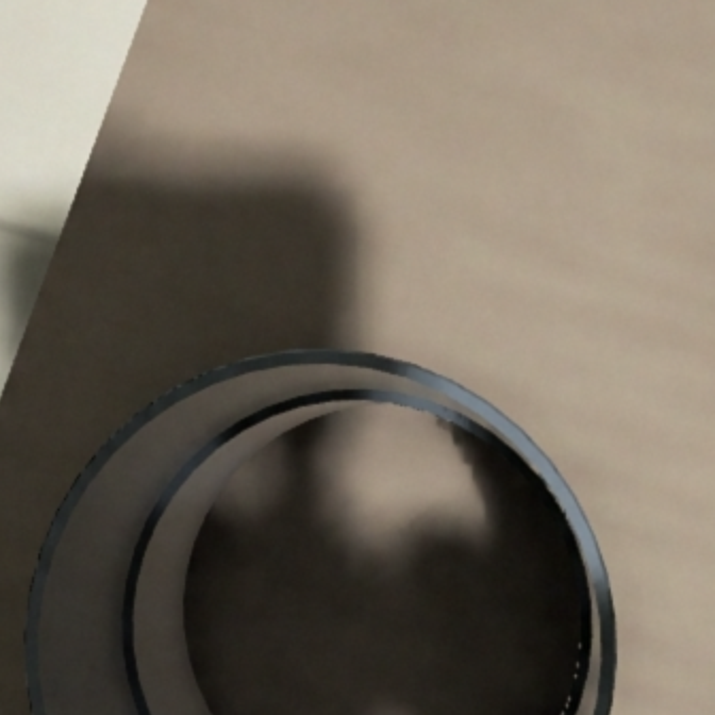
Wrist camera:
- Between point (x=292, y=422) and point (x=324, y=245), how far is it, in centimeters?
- Around 3.2 centimeters.
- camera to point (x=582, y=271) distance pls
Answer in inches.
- It's 8.9 inches away.
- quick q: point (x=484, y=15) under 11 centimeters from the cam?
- No.
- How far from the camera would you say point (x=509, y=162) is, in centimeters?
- About 23.0 centimeters from the camera.
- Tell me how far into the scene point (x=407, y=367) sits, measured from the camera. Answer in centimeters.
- About 16.4 centimeters.
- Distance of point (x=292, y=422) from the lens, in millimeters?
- It's about 224 millimeters away.
